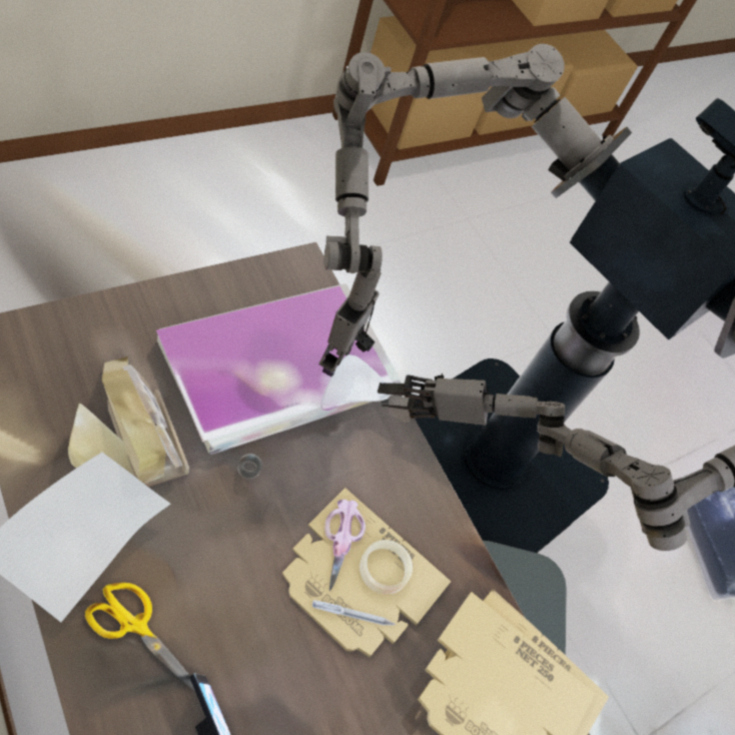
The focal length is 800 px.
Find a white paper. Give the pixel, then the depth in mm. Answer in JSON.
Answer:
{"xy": [98, 501], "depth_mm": 1357}

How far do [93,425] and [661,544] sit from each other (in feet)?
3.187

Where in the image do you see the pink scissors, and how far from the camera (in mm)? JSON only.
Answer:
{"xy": [338, 545], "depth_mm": 1453}

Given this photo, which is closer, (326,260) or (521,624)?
(326,260)

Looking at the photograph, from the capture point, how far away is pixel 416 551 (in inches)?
58.80

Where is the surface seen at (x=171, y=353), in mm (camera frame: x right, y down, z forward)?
(-378, -26, 1551)

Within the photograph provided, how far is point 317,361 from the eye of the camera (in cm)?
161.9

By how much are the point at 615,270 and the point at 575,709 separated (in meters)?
0.784

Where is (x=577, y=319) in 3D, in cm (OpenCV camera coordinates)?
(44.6, -10.1, 169.9)

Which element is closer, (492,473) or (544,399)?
(544,399)

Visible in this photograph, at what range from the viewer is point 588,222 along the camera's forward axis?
1.528 meters

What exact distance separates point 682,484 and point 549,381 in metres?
0.562

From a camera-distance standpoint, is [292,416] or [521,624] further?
[292,416]

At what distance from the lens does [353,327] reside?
1438mm

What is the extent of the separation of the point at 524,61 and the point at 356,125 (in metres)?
0.334

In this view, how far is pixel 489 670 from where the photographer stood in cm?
134.5

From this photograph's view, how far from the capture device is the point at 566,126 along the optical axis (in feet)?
4.901

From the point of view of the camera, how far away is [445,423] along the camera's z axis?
2.289 m

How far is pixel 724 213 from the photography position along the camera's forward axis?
1402 mm
